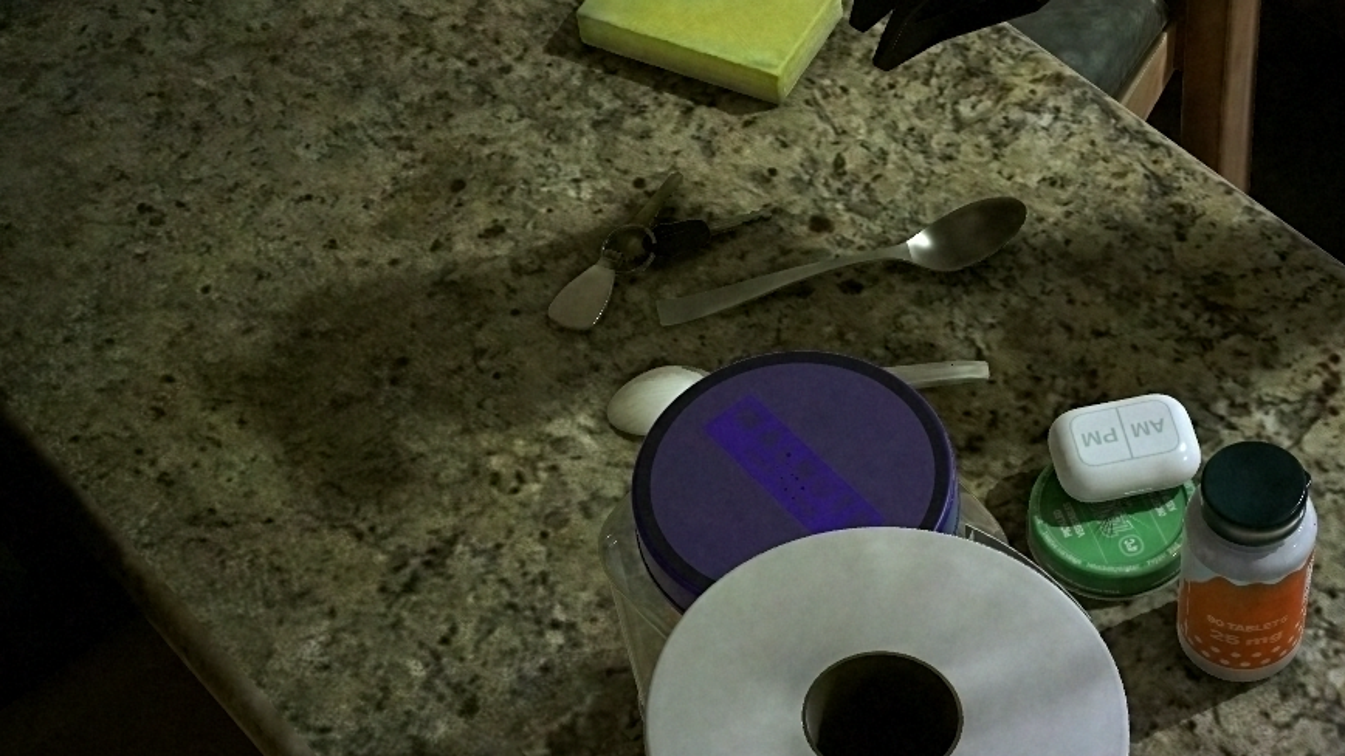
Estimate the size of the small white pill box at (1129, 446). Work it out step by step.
Physical span: about 5.9 cm
Edges: (1053, 462), (1194, 434)
Apparent span = sqrt((1194 - 1053)^2 + (462 - 434)^2) = 144 px
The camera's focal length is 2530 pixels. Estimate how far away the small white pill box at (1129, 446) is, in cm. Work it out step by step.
Distance from the camera = focal length * physical span / apparent span = 2530 * 5.9 / 144 = 103.7 cm
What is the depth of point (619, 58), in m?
1.257
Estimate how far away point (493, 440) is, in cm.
112.2
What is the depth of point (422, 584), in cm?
107.9
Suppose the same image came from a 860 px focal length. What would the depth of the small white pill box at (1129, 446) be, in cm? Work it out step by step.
Distance from the camera = focal length * physical span / apparent span = 860 * 5.9 / 144 = 35.2 cm
